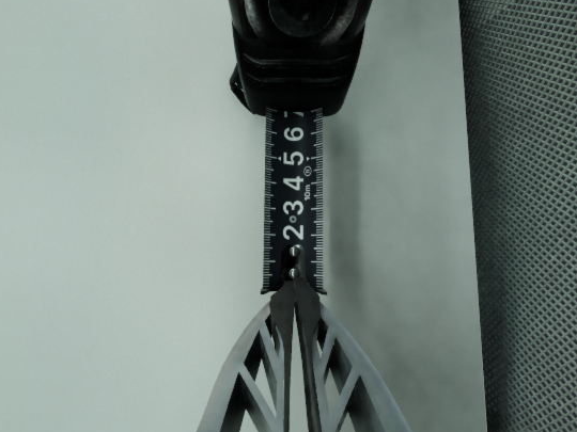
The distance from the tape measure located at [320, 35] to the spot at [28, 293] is 263 millimetres.
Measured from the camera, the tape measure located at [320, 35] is 93 millimetres away.
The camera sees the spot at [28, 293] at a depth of 224 millimetres.
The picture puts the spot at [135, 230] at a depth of 231 millimetres.
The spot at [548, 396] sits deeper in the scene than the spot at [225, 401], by 128 millimetres.
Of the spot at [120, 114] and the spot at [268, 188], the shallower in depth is the spot at [268, 188].
